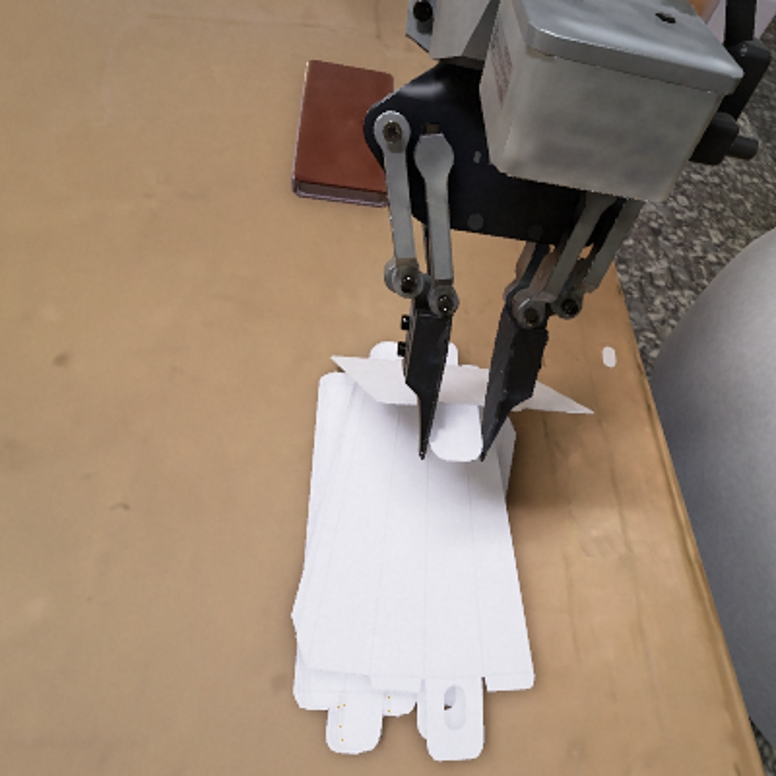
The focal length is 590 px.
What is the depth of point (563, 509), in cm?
41.5
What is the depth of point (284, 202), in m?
0.50
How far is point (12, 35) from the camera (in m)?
0.52
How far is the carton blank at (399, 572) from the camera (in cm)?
36.4
